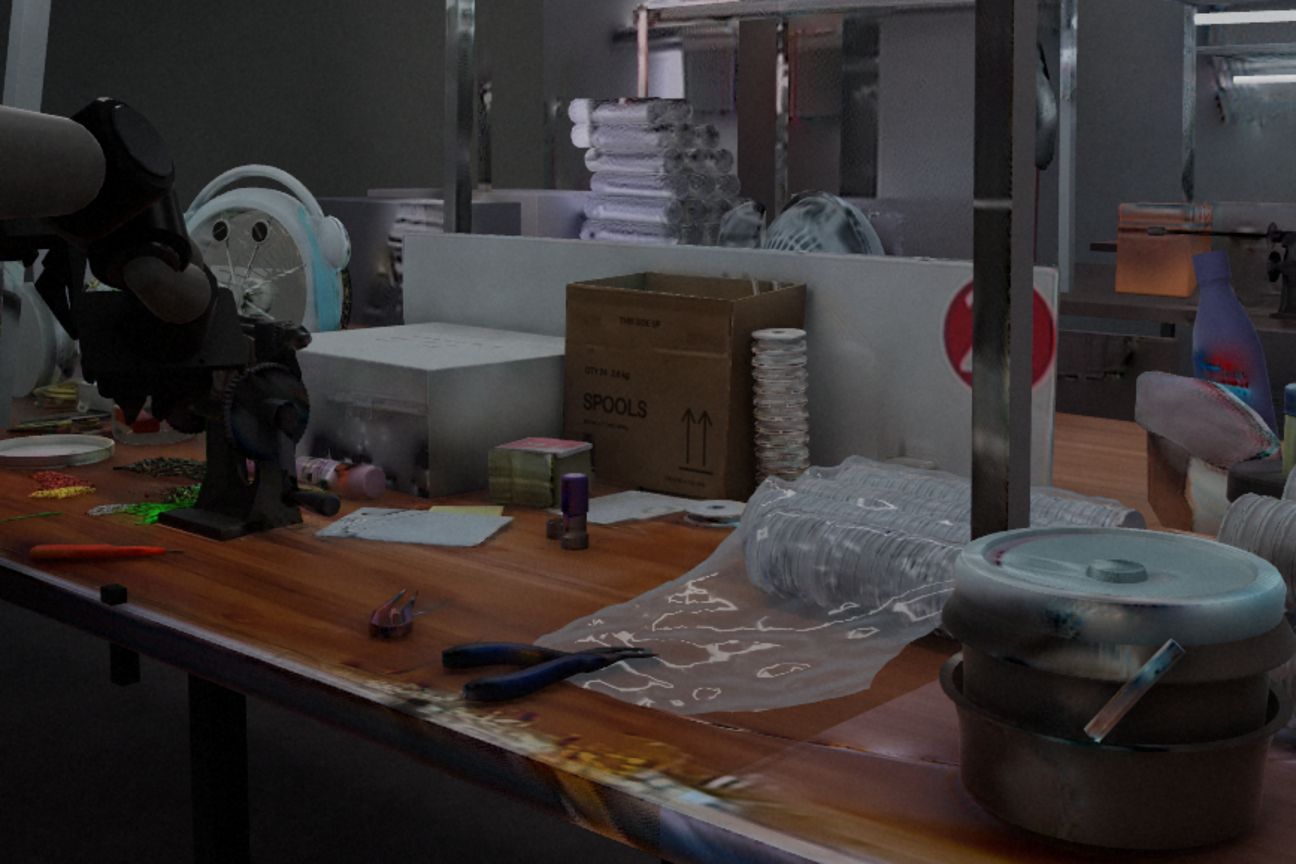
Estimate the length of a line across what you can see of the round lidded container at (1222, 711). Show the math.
Actual span ≈ 13.5 cm
Edges: (957, 712), (1273, 736)
Span in pixels = √((1273 − 957)² + (736 − 712)²) = 317 px
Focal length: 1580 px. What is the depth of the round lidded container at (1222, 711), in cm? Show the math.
Depth = focal length × actual span ÷ span in pixels = 1580 × 13.5 ÷ 317 = 67.3 cm
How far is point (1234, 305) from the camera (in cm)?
127.4
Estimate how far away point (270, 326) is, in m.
1.219
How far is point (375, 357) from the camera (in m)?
1.416
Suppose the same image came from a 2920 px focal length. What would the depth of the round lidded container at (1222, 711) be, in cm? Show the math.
Depth = focal length × actual span ÷ span in pixels = 2920 × 13.5 ÷ 317 = 124.4 cm
